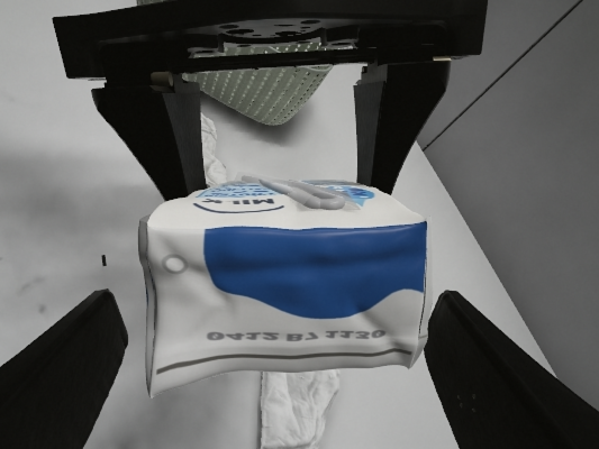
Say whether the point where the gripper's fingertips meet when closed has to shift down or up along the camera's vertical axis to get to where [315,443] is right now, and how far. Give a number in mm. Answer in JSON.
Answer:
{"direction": "down", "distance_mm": 123}

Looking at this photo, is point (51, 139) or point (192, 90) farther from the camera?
point (51, 139)

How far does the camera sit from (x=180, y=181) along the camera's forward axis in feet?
0.413

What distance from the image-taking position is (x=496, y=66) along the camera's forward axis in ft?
1.497

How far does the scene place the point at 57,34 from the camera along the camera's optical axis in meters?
0.114

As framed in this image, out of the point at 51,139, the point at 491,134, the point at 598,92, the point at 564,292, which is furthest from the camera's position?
the point at 491,134

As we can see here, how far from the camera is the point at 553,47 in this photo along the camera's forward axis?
40.3cm

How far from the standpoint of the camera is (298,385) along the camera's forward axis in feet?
0.834

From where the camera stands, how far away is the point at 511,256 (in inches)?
17.78

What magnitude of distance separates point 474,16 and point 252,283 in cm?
11.6

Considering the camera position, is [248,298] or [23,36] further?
[23,36]

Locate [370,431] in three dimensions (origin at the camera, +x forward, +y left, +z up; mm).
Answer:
(275, -55, -163)

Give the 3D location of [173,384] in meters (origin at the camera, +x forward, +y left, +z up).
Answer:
(0.075, 0.027, -0.035)

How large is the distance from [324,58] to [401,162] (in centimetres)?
4.7

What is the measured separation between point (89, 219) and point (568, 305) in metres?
0.492

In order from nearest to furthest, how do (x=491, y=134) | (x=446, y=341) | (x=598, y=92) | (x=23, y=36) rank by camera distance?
(x=446, y=341), (x=23, y=36), (x=598, y=92), (x=491, y=134)

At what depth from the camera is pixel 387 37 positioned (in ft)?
0.414

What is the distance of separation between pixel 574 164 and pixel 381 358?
42.8 cm

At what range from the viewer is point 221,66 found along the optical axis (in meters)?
0.126

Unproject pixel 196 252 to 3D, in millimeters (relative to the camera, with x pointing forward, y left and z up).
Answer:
(74, 22, -6)

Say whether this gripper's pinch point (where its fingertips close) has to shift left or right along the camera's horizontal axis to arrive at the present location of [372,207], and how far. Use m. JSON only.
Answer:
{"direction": "right", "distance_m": 0.025}

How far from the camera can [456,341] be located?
0.083 m

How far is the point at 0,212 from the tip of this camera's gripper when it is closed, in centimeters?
24.0

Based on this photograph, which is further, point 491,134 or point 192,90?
point 491,134

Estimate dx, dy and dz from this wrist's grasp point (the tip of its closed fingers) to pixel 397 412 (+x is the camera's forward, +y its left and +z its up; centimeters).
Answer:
(19.7, -8.8, -13.3)

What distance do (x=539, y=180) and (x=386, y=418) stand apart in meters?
0.327

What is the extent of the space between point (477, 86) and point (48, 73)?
49.7cm
